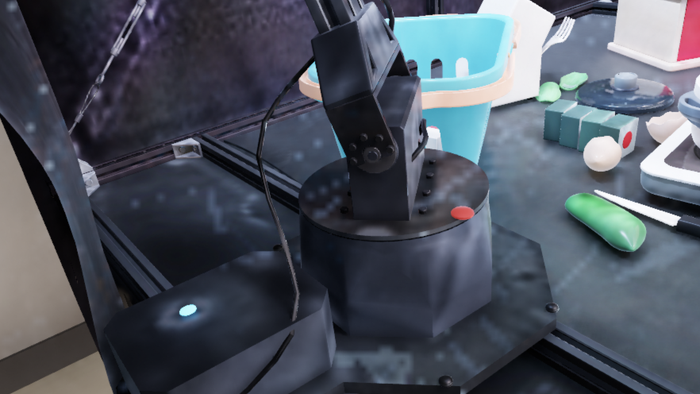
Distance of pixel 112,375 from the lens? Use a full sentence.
Measured from the camera, pixel 112,375 is 349 mm away.
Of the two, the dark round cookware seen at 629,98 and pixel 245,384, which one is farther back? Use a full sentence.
Of the dark round cookware seen at 629,98 and pixel 245,384, the one farther from the camera is the dark round cookware seen at 629,98.
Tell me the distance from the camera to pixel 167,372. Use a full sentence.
The depth of pixel 167,372 is 291 mm.
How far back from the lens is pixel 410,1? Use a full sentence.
From the lens, pixel 410,1 is about 924 mm away.
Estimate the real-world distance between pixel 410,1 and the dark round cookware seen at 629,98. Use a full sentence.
Pixel 410,1 and the dark round cookware seen at 629,98 sit about 369 mm from each other.
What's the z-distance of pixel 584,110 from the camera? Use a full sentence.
Along the camera's viewing axis, pixel 584,110 is 637 mm out.
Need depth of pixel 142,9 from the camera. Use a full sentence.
The camera depth at pixel 142,9 is 661 mm.
